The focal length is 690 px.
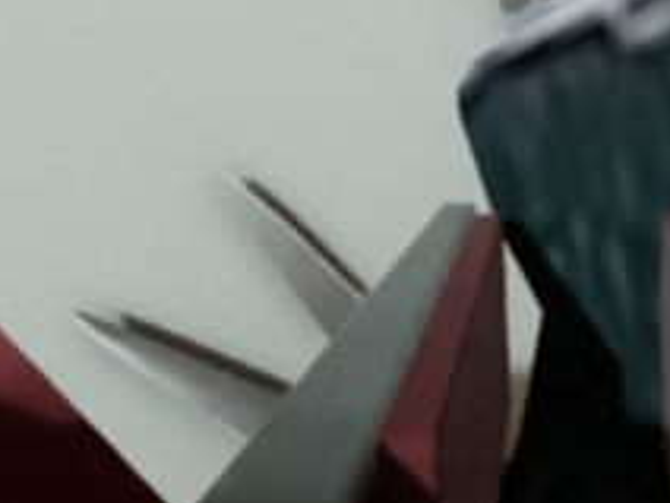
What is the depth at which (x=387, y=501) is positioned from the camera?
3.5cm

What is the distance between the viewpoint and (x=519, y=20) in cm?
16.1

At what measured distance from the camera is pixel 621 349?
6.8 centimetres

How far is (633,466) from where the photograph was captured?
65 millimetres
